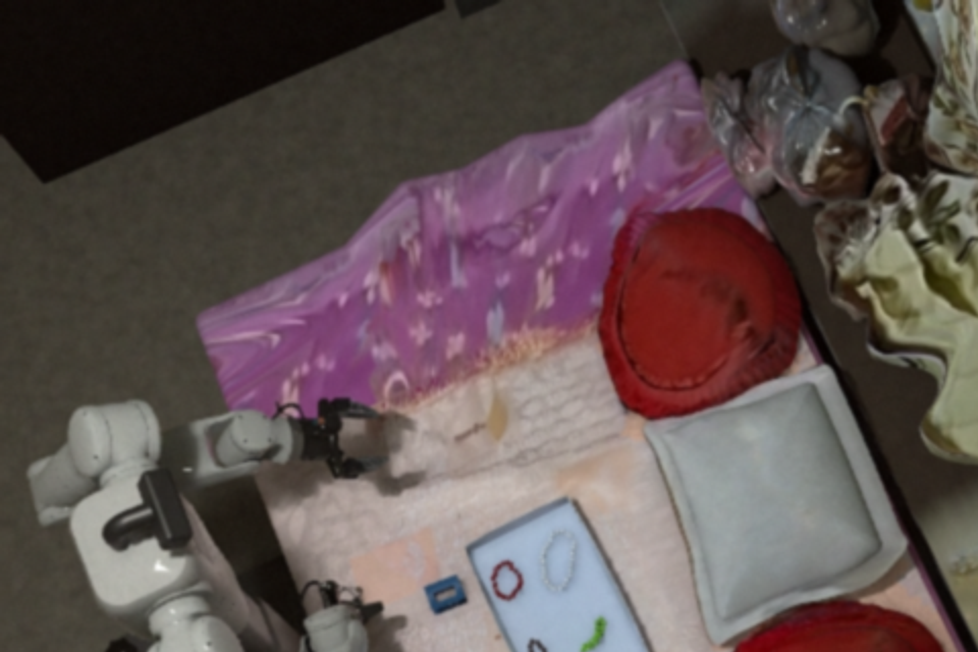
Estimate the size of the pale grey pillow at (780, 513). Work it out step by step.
Physical size ≈ 40.6 cm
Edges: (740, 395), (810, 600)
Size in the image = √((810 - 740)² + (600 - 395)²) = 217 px
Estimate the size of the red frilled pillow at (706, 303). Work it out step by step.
Physical size ≈ 37.9 cm
Edges: (597, 331), (794, 282)
Size in the image = √((794 - 597)² + (331 - 282)²) = 203 px
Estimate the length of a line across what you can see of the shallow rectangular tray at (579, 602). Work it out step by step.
Physical size ≈ 22.1 cm
Edges: (501, 631), (611, 576)
Size in the image = √((611 - 501)² + (631 - 576)²) = 123 px
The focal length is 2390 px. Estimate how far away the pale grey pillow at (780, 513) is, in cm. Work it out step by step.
Distance = focal length · physical size / size in the image = 2390 · 40.6 / 217 = 447.2 cm
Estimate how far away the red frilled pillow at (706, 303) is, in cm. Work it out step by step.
Distance = focal length · physical size / size in the image = 2390 · 37.9 / 203 = 446.2 cm
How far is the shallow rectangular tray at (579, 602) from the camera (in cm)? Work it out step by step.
Distance = focal length · physical size / size in the image = 2390 · 22.1 / 123 = 429.4 cm
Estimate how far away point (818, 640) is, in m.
4.17
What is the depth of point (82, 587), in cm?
498.2
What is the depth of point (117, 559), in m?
3.64
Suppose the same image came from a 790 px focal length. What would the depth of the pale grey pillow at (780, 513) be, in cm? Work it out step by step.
Distance = focal length · physical size / size in the image = 790 · 40.6 / 217 = 147.8 cm
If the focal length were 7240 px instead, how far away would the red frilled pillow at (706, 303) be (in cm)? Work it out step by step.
Distance = focal length · physical size / size in the image = 7240 · 37.9 / 203 = 1351.7 cm
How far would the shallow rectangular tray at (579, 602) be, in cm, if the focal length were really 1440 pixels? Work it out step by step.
Distance = focal length · physical size / size in the image = 1440 · 22.1 / 123 = 258.7 cm
